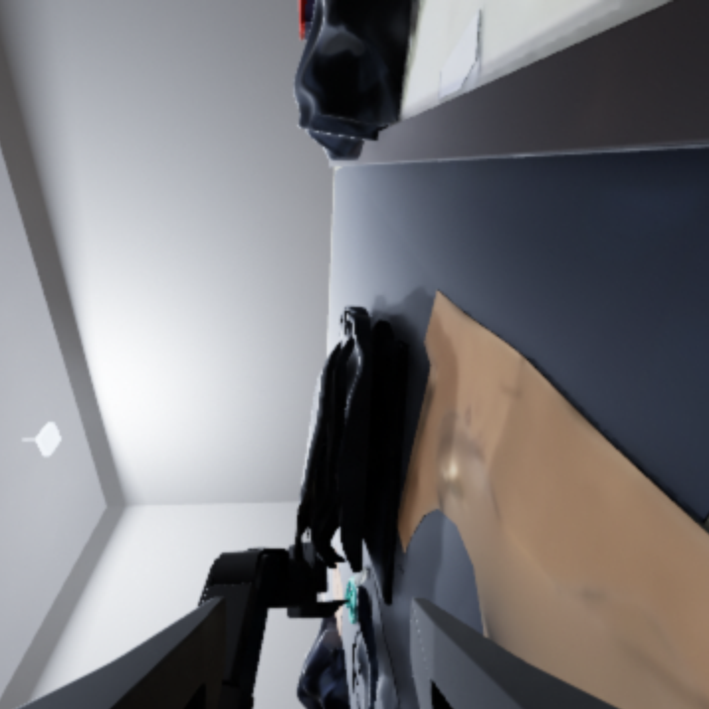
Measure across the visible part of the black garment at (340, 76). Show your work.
Actual size ≈ 12.2 cm
Opposite edges: (297, 71), (401, 84)
Size in the image = √((401 - 297)² + (84 - 71)²) = 105 px
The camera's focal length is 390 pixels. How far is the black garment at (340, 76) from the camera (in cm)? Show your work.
Depth = focal length · actual size / size in the image = 390 · 12.2 / 105 = 45.3 cm
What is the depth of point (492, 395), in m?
0.223
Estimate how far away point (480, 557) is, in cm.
23.8
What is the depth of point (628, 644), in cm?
13.2
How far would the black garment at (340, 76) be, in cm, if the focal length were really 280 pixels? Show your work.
Depth = focal length · actual size / size in the image = 280 · 12.2 / 105 = 32.5 cm
